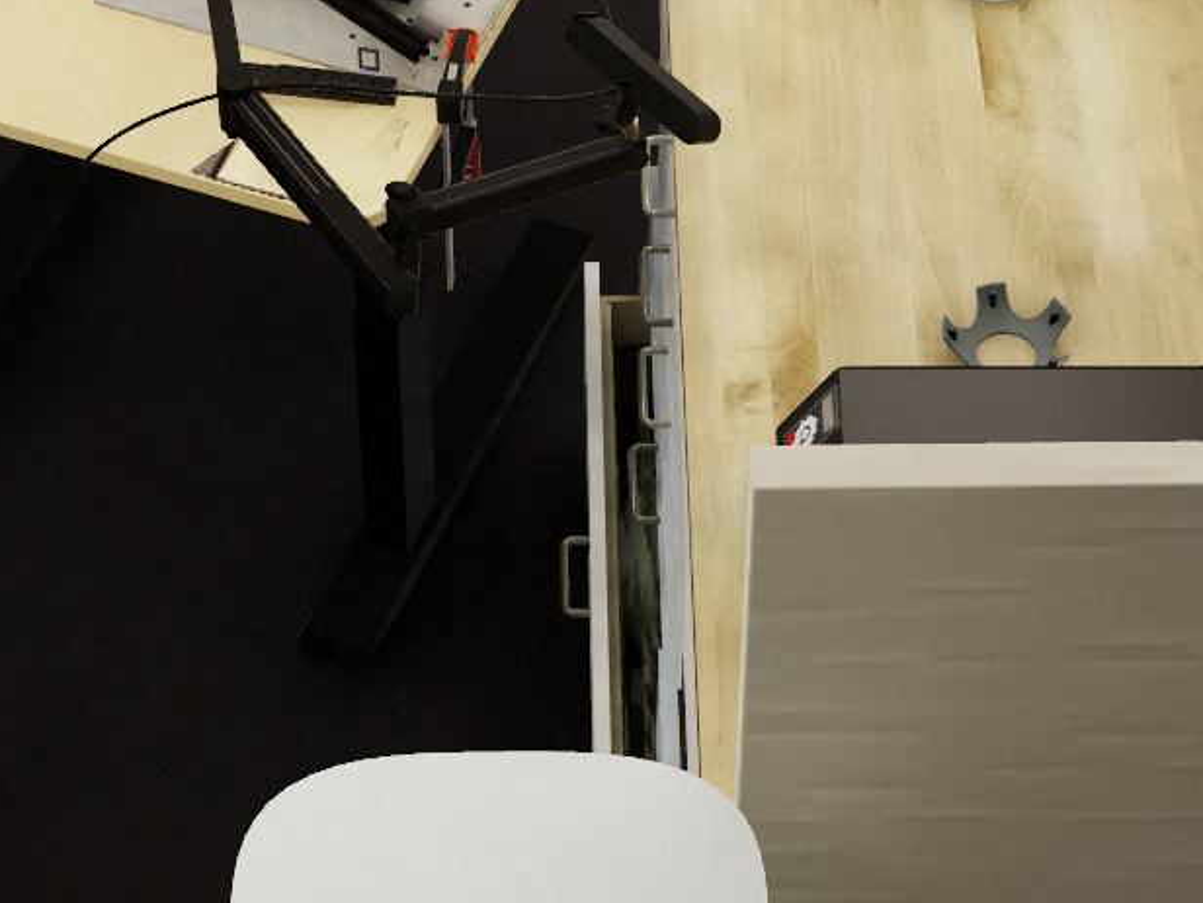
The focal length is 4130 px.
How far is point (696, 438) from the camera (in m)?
3.476
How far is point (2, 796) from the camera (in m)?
4.341
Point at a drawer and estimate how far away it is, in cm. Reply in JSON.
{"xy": [598, 329], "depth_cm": 441.7}
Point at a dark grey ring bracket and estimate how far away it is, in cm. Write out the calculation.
Position in the image: (1049, 331)
Endpoints: (941, 323), (1068, 323)
Size in the image = 1068 - 941 = 127 px
Physical size: about 10.9 cm
Depth = focal length * physical size / size in the image = 4130 * 10.9 / 127 = 354.5 cm
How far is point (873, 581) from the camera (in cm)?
218.3
